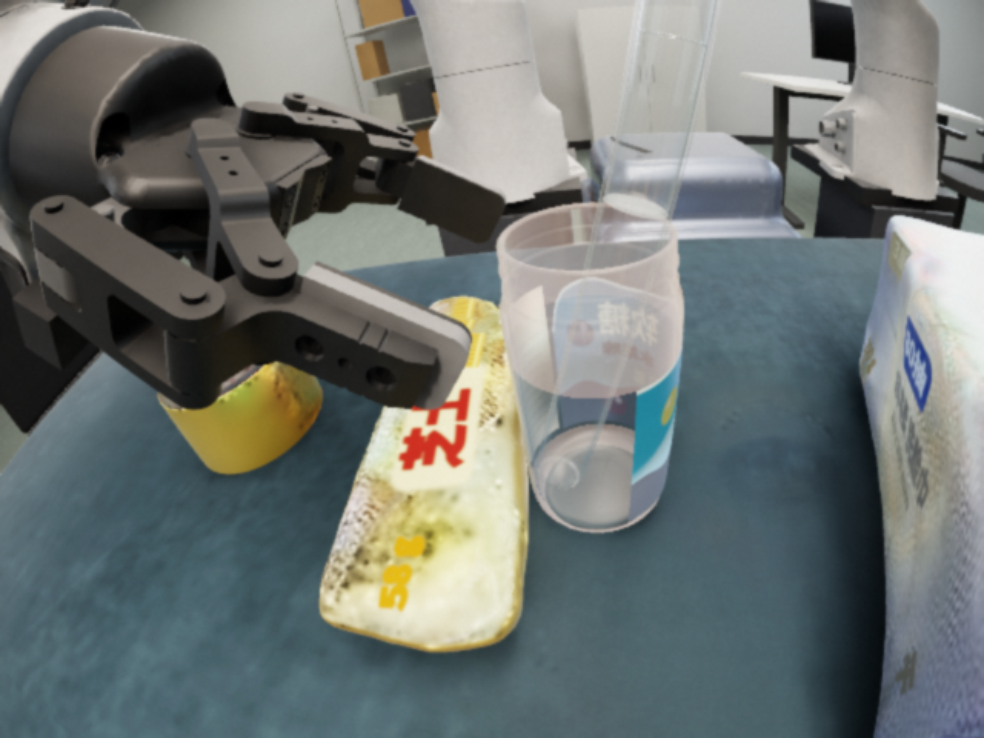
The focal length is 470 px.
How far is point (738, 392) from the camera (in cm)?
21.8
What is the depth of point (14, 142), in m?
0.08
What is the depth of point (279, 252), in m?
0.08
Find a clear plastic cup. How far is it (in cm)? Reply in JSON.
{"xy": [583, 337], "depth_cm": 11.5}
